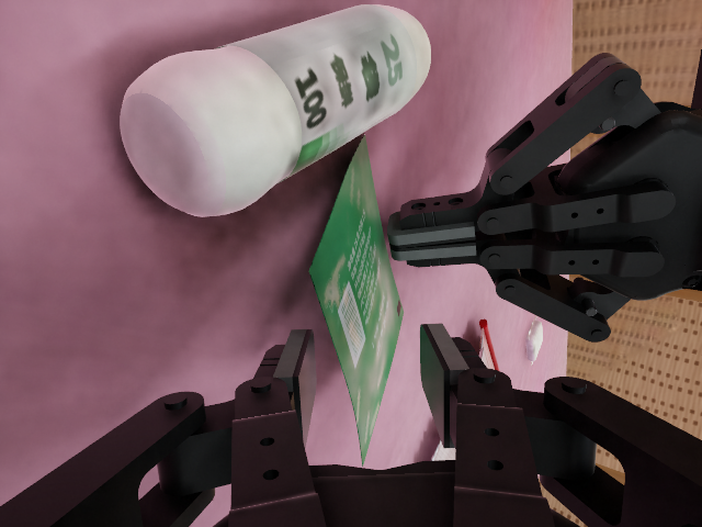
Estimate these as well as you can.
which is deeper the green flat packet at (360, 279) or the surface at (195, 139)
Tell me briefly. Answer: I think the green flat packet at (360, 279).
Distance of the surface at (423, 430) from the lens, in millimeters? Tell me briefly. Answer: Estimated at 319 millimeters.
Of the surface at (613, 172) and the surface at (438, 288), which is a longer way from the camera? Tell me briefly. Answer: That would be the surface at (438, 288).
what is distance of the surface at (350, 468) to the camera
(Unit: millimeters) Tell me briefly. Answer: Estimated at 85 millimeters.
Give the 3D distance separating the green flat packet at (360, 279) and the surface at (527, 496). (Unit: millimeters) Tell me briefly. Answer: Roughly 112 millimeters in a straight line.
